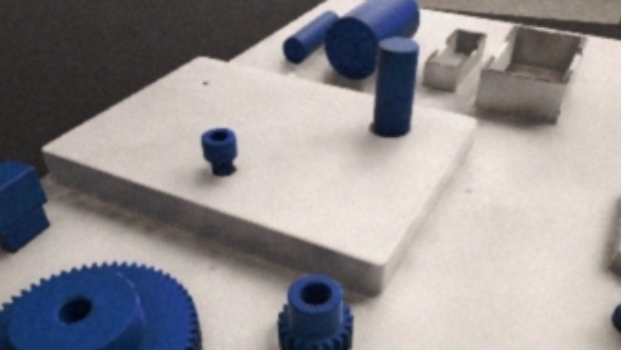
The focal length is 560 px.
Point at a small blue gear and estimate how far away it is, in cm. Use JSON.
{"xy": [317, 310], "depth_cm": 14.8}
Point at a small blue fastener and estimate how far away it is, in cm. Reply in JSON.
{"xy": [218, 147], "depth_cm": 19.9}
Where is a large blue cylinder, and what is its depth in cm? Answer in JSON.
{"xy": [358, 28], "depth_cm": 28.4}
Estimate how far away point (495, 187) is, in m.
0.226
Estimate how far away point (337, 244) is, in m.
0.179
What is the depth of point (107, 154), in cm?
22.0
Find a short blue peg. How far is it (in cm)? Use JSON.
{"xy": [398, 55], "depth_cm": 20.7}
